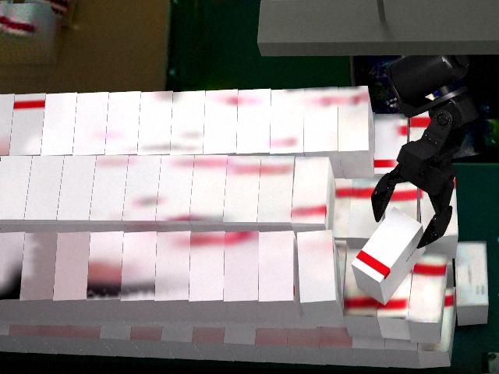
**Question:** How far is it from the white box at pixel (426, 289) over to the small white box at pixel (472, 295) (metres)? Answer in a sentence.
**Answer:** The vector from the white box at pixel (426, 289) to the small white box at pixel (472, 295) has a length of 0.16 m.

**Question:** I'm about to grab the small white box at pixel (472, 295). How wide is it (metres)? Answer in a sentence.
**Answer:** In reality, the small white box at pixel (472, 295) is 0.06 m wide.

